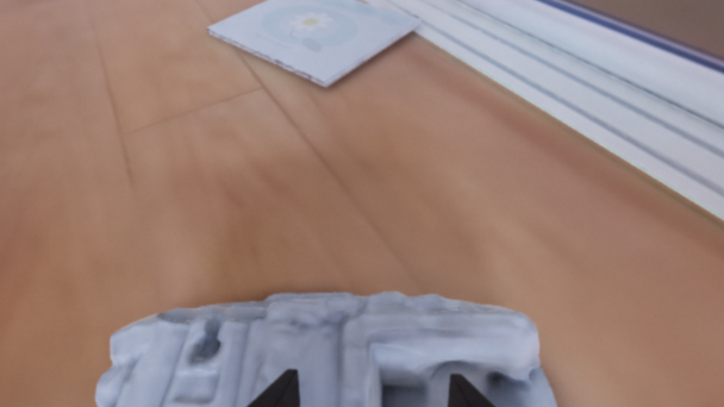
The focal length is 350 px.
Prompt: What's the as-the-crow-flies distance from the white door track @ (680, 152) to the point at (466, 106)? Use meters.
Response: 0.183 meters

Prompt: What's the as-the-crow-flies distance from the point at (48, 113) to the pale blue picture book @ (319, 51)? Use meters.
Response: 0.305 meters

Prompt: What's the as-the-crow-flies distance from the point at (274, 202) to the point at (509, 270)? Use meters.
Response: 0.183 meters

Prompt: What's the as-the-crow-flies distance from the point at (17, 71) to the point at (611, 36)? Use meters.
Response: 0.694 meters

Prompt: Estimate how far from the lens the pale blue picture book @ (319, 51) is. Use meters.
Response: 0.425 meters

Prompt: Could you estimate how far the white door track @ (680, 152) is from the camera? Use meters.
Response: 0.308 meters

